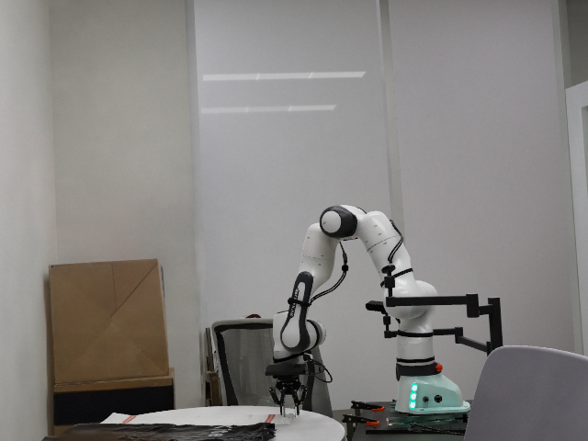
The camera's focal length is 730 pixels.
* **sensor-to-tall cardboard box @ (96, 305) distance:** 3.4 meters
* **farther item, point (172, 335) vs point (0, 217):** Point (172, 335)
* **point (145, 304) compared to point (522, 375), nearer:** Point (522, 375)
* **point (375, 407) depth:** 2.4 meters
* **Euclidean the tall cardboard box @ (96, 305)–point (145, 304):** 0.2 meters
* **point (157, 208) depth (from camera):** 3.8 meters
